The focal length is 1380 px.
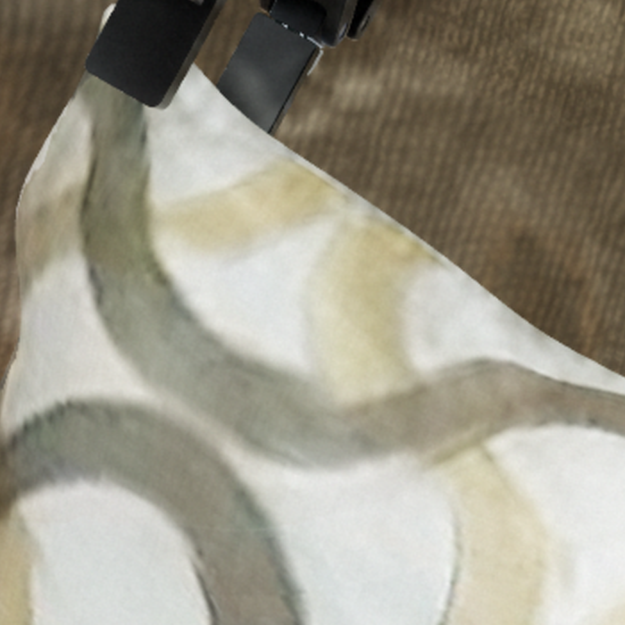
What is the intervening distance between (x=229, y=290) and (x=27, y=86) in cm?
25.8

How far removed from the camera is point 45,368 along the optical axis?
0.34m

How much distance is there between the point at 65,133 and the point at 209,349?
0.274 ft

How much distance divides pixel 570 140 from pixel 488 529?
24.4 centimetres

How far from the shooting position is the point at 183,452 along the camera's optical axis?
31.5 cm

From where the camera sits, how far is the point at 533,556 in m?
0.29

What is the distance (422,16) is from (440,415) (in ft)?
0.81

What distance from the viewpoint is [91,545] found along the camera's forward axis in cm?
32.5

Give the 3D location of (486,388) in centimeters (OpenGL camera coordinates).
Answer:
(4.0, -1.7, -31.6)

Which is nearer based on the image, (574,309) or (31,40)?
(574,309)

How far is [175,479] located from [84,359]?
0.04 metres

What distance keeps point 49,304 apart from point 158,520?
0.205 feet

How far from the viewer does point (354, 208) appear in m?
0.35

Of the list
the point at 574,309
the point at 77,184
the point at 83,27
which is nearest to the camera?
the point at 77,184

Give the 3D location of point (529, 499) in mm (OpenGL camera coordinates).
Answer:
(47, -40, -298)

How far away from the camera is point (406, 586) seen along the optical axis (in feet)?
0.95

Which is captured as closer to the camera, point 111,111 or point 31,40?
point 111,111

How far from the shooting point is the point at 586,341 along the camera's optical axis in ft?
1.64

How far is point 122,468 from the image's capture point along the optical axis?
1.060ft

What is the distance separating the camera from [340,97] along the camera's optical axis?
1.719 feet

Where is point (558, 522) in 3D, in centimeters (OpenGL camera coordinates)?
(5.2, -4.5, -29.6)

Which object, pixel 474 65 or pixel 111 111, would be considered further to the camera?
pixel 474 65

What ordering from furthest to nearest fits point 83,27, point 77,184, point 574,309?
point 83,27
point 574,309
point 77,184
